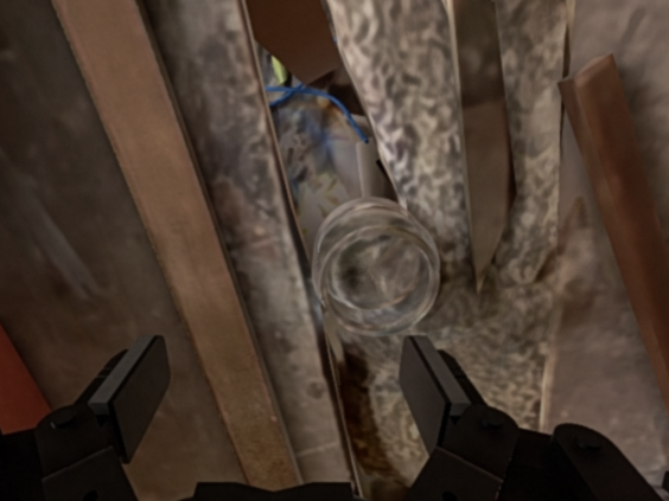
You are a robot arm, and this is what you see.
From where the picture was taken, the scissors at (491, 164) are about 21.4 centimeters away.
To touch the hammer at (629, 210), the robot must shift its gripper 20.8 centimeters right, 3.2 centimeters up and 10.4 centimeters forward.
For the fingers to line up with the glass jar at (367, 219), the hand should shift 4.3 centimeters right.
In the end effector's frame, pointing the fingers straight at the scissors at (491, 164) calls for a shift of 12.2 centimeters right and 5.8 centimeters up.
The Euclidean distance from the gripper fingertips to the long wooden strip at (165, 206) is 14.7 centimeters.
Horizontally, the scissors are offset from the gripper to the right.
